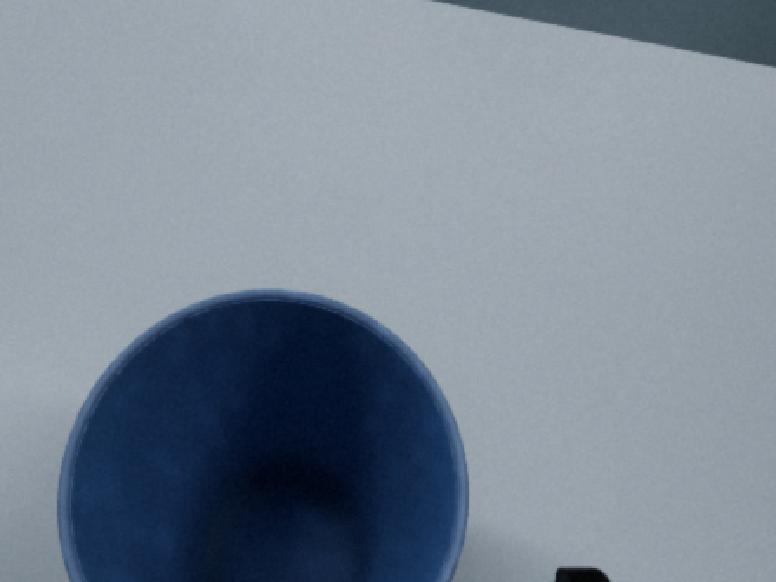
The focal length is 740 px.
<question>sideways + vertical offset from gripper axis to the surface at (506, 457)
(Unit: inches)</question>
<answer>2.9 in right; 2.0 in down</answer>
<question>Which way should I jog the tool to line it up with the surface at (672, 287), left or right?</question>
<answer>right</answer>
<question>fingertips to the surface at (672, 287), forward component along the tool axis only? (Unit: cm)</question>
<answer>16.4 cm</answer>
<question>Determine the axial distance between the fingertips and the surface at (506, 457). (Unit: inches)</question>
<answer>4.7 in</answer>
